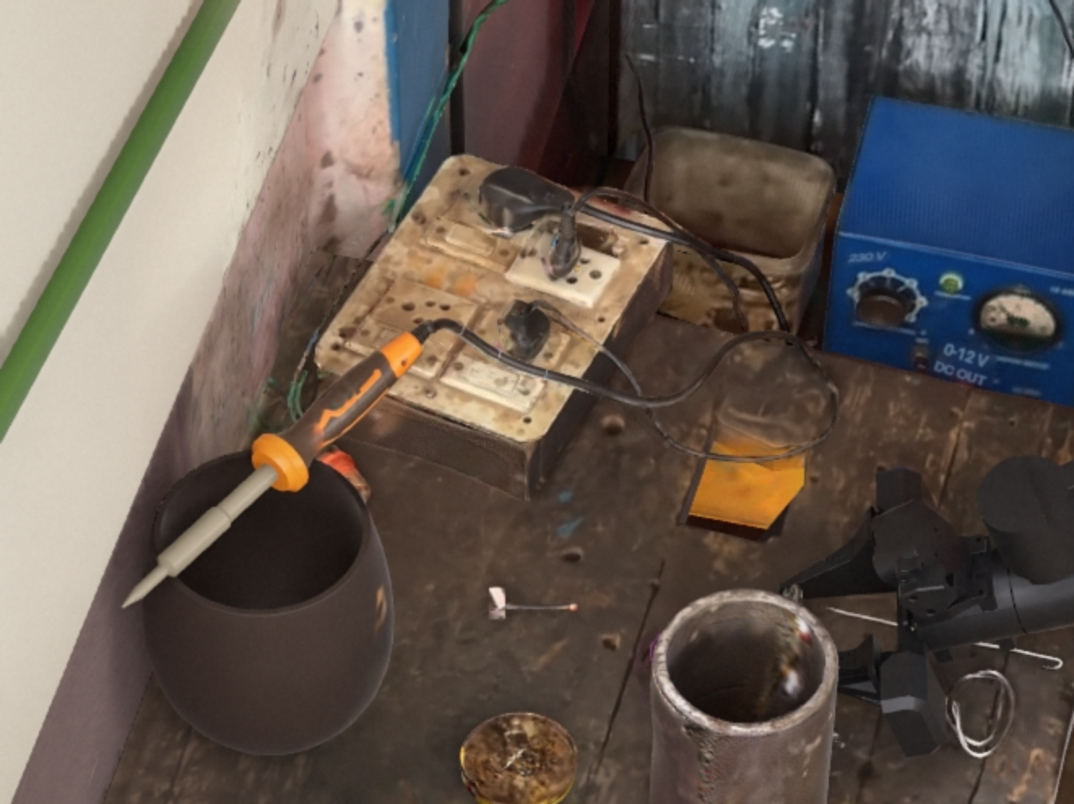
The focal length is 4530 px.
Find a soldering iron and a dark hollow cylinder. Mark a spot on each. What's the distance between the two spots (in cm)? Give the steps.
Soldering iron: at (342, 410), depth ≈ 277.9 cm
Dark hollow cylinder: at (744, 743), depth ≈ 267.5 cm
Offset across the image ≈ 32.0 cm
Depth offset = 277.9 - 267.5 = 10.4 cm
Distance = √(offset across the image² + depth offset²) = √(32.0² + 10.4²) = 33.6 cm
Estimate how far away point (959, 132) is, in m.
3.370
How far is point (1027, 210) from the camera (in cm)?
332.6
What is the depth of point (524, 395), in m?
2.949
